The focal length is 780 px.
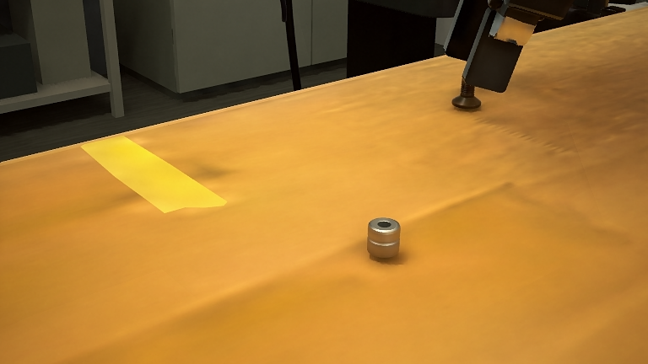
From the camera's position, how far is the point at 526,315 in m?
0.238

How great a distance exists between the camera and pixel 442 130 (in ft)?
1.237

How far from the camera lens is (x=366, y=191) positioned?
0.314m

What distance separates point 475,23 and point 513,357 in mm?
238

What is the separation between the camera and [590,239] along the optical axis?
28.1 centimetres

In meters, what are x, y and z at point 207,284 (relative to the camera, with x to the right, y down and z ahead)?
(-0.038, 0.033, 0.251)

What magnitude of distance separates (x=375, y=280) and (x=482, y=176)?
0.096 m

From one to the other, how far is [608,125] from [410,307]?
0.196 meters

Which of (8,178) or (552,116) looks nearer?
(8,178)

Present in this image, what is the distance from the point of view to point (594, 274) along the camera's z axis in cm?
26.0

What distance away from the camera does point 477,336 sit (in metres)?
0.228

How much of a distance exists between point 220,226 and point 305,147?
82 mm

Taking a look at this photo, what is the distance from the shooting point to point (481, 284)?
253 millimetres

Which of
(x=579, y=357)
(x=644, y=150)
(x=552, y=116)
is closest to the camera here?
(x=579, y=357)

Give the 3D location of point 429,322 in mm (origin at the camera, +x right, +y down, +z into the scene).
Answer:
(32, 42, 234)

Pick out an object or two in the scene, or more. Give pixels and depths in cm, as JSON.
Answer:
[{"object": "metal sleeve", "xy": [385, 241], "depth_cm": 26.1}]

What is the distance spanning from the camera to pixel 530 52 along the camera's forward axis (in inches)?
19.84

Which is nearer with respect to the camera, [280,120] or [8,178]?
[8,178]
